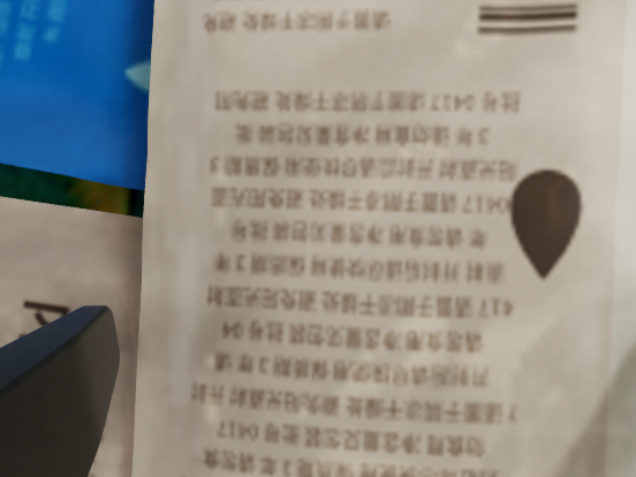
How far is the pale pink packet at (471, 311) from me, looking through this camera?
10.7 centimeters
depth of the point at (239, 43)
11.6 centimeters
How far from the camera would you say the point at (501, 122) is?
10.9 centimeters
In this photo, does the point at (122, 410) lie less than 28 centimeters from the point the shot was taken from? Reply YES or NO.
YES
Where along the depth axis is the point at (534, 449), counting from the camera?
10.5 centimeters
Between the point at (604, 296) and the pale pink packet at (471, 311), what's the distance?
2.0 centimeters
